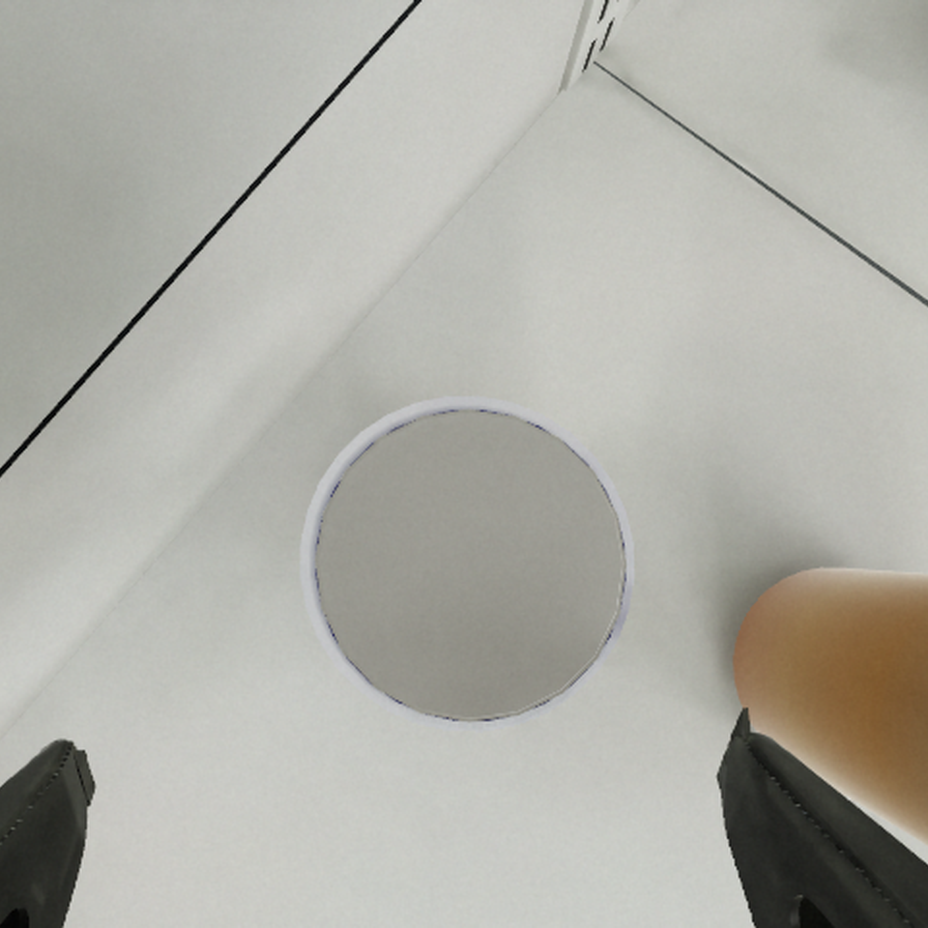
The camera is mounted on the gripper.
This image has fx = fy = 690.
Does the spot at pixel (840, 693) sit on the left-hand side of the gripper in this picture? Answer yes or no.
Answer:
No.
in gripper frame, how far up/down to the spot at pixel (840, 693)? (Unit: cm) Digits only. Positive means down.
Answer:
4.1
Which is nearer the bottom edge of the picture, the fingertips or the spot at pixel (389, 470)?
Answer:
The fingertips.
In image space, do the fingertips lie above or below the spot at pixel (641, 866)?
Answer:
Above.
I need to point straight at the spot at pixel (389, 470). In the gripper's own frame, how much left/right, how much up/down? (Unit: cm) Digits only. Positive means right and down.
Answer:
[-0.3, -2.6]
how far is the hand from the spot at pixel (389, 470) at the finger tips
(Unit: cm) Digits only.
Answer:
4.8
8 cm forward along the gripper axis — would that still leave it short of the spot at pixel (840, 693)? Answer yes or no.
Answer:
No.
